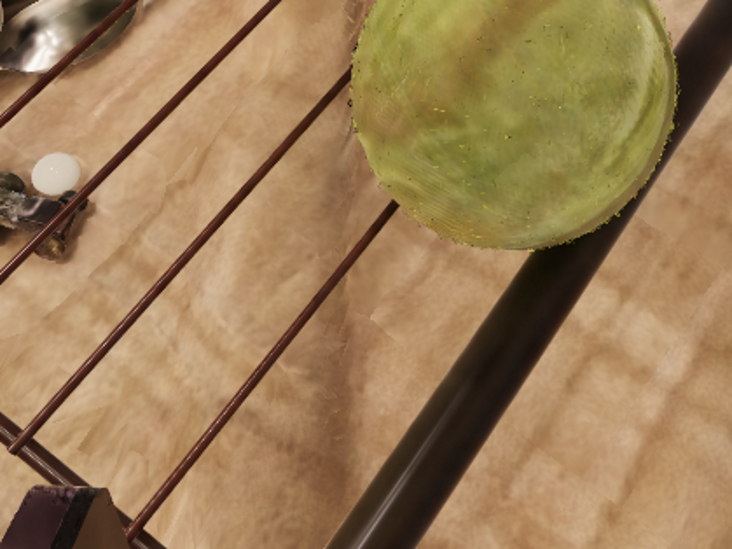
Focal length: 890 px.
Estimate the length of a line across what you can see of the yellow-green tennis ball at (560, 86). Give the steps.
Actual size ≈ 6.1 cm
Endpoints: (351, 79), (681, 91)
Size in the image = sqrt((681 - 351)^2 + (91 - 79)^2) = 330 px
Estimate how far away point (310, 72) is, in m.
0.370
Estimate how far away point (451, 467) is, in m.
0.168
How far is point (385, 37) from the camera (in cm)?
15.8
